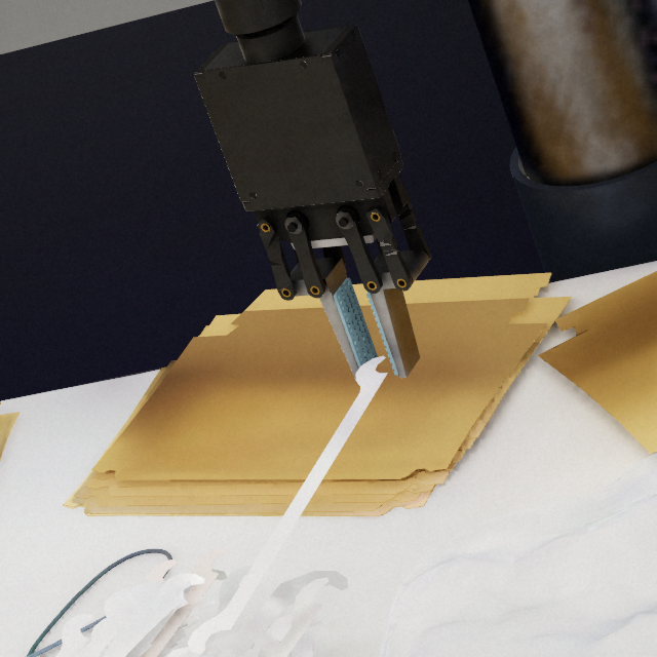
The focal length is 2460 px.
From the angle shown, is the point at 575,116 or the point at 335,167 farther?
the point at 575,116

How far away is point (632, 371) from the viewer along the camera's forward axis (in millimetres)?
1669

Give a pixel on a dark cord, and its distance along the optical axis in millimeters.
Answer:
(91, 582), 1684 millimeters

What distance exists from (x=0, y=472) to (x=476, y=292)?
0.385 metres

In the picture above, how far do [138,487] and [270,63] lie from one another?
1.520 feet

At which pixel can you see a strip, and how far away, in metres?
[193,598], 1.476 metres

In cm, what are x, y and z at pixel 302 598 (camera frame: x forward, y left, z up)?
(143.4, 1.5, -15.7)

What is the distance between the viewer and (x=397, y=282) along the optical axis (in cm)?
145.9

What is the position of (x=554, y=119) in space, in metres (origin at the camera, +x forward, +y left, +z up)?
(1.830, -0.168, 0.155)

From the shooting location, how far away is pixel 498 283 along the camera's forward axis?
6.063 feet

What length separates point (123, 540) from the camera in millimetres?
1722

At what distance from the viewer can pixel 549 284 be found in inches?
72.19

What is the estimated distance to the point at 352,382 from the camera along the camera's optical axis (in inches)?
70.42

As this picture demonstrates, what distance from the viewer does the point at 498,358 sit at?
68.85 inches

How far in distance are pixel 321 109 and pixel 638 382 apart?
362 mm

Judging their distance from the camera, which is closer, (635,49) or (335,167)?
(335,167)

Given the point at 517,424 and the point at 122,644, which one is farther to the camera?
the point at 517,424

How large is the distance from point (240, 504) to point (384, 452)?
107 millimetres

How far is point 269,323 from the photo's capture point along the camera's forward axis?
190.9cm
